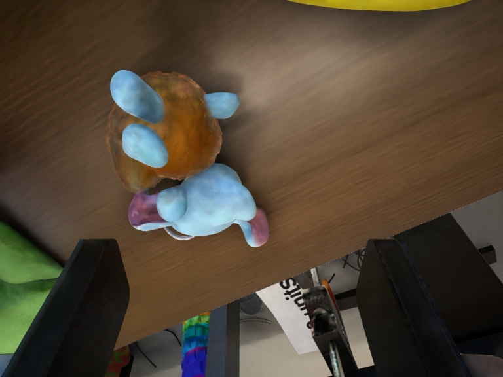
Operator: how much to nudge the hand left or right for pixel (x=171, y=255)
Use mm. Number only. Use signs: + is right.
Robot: -46
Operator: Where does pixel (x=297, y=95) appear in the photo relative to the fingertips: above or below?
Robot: above
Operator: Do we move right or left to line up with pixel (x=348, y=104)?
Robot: right
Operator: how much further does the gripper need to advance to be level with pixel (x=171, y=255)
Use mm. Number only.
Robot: 91
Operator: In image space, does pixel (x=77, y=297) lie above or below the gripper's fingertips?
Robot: below
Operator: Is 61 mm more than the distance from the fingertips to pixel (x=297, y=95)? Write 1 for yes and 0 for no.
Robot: 0
